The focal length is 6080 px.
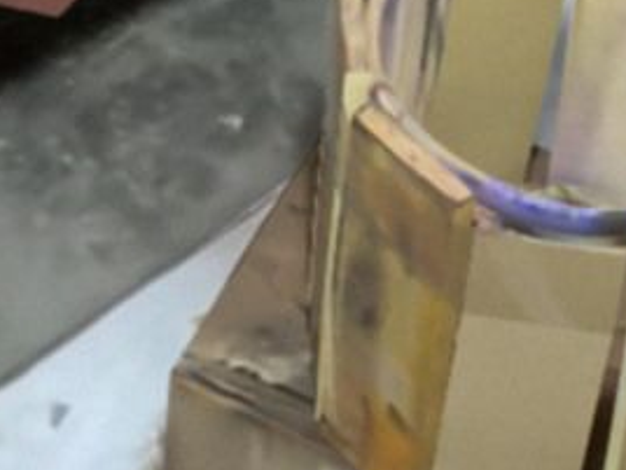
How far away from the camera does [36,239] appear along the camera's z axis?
7.863 feet

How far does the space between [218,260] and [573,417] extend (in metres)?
0.29

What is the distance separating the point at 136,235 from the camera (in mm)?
2401

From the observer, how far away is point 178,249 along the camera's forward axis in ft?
7.87

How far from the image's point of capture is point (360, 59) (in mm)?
2075

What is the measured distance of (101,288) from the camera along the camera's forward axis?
2.38 m

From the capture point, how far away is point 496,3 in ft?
7.21

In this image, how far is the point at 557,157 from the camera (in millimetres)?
2284

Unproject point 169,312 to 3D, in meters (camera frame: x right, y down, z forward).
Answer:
(-0.056, 0.030, 2.374)

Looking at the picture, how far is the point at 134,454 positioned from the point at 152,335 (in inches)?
2.21

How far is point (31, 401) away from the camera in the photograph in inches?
92.34

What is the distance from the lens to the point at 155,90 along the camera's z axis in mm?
2443

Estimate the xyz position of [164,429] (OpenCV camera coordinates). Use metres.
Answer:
(-0.057, 0.075, 2.342)

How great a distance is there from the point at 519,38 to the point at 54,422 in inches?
10.09

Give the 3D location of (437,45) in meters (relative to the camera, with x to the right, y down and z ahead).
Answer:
(0.045, -0.069, 2.207)
